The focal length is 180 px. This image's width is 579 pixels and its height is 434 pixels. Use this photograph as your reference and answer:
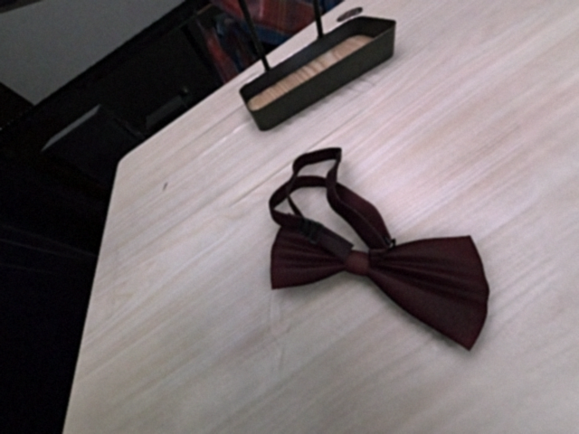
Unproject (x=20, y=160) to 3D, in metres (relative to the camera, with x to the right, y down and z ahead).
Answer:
(-1.417, -0.298, 0.973)

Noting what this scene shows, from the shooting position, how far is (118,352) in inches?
6.22

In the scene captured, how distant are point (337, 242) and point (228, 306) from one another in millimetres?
98

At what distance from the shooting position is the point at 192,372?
0.13 m

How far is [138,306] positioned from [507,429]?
25.1cm

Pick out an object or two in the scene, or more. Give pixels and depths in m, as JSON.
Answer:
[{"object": "black hook rack", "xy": [276, 89], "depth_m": 0.282}, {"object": "dark red bow tie", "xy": [437, 278], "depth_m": 0.097}]

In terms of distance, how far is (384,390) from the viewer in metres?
0.09

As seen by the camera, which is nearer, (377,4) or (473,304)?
(473,304)

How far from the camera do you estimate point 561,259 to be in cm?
9.3

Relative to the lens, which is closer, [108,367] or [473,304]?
[473,304]

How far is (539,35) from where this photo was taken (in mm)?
168

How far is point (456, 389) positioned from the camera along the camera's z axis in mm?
84

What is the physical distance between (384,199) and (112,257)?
1.026ft

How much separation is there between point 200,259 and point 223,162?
0.443ft

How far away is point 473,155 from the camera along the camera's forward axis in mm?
134

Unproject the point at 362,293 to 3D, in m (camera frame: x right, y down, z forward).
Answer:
(0.046, 0.048, 0.116)

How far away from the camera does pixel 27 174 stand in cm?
80.3

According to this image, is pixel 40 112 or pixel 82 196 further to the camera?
pixel 82 196
